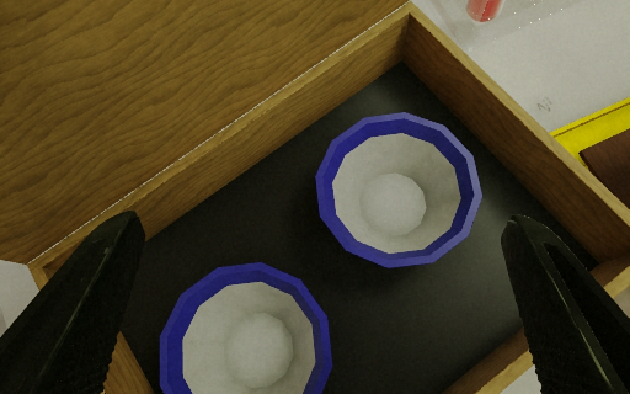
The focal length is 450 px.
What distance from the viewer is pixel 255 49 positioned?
203mm

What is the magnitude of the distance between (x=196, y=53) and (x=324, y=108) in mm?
114

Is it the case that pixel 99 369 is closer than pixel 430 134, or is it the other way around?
pixel 99 369

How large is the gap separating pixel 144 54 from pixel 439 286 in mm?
187

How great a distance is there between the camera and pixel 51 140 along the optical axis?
0.558ft

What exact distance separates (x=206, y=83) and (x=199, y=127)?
0.031 metres

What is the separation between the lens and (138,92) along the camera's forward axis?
7.03 inches

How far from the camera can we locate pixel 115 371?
0.225 meters

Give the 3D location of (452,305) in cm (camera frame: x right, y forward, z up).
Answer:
(7.5, 24.6, -6.0)

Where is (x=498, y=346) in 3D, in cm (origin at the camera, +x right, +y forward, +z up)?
(9.7, 23.7, -7.9)

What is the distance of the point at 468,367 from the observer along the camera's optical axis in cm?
23.6

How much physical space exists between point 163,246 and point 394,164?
147 millimetres

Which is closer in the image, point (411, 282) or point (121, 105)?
point (121, 105)

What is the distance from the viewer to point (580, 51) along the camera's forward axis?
37.7 centimetres

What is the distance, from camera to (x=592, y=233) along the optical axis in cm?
23.4

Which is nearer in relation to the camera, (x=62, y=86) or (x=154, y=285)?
(x=62, y=86)

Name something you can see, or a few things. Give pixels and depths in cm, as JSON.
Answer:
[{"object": "dish", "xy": [382, 208], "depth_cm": 25.8}]

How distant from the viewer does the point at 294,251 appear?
26.3 centimetres
